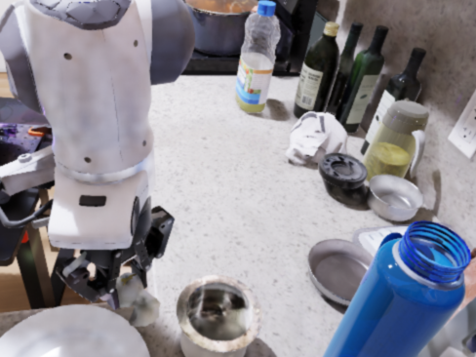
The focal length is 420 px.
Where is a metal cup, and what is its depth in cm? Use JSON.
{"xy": [211, 315], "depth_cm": 63.4}
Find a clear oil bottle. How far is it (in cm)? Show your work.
Pixel: (256, 67)
Edge pixels: (249, 113), (265, 15)
Size in pixels = √((265 - 249)² + (113 - 15)²) = 99 px
Real size ≈ 24.7 cm
Distance from the camera = focal length · real size / size in pixels = 420 · 24.7 / 99 = 104.8 cm
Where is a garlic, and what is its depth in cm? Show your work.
Pixel: (130, 288)
Edge pixels: (123, 273), (150, 323)
Size in pixels = √((150 - 123)² + (323 - 273)²) = 57 px
Real size ≈ 6.5 cm
Distance from the camera = focal length · real size / size in pixels = 420 · 6.5 / 57 = 47.9 cm
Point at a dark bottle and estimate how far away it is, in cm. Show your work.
Pixel: (312, 99)
Edge pixels: (301, 72), (334, 82)
Size in pixels = √((334 - 301)² + (82 - 72)²) = 34 px
Real size ≈ 8.7 cm
Distance from the camera = focal length · real size / size in pixels = 420 · 8.7 / 34 = 107.5 cm
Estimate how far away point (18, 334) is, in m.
0.562
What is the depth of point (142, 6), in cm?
37.5
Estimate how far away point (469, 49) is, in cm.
77.2
